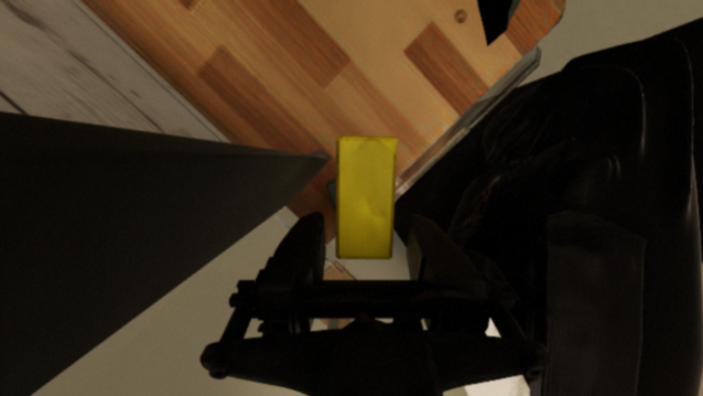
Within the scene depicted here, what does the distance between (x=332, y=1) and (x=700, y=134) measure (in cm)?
36.5

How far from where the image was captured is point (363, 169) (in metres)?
0.116

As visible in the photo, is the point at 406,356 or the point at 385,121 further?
the point at 385,121

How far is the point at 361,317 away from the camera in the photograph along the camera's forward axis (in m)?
0.076

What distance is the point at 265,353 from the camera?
0.234ft

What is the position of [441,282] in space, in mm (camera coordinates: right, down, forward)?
(30, 28, 84)

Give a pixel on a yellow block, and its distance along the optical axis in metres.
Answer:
(372, 178), 0.116 metres

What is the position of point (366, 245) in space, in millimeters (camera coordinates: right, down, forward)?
(7, 23, 123)

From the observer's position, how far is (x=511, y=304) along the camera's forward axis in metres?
0.087

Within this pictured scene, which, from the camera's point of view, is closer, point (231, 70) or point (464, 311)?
point (464, 311)

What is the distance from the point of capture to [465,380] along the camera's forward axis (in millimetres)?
78

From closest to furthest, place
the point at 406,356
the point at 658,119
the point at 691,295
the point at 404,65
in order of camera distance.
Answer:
the point at 406,356 < the point at 404,65 < the point at 658,119 < the point at 691,295

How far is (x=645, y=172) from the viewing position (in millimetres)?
222

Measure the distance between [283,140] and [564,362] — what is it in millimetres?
337

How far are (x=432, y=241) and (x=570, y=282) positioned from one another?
21.0cm

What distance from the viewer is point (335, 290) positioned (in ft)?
0.307

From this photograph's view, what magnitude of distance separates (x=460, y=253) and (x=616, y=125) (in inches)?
9.44

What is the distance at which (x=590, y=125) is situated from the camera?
0.237 m
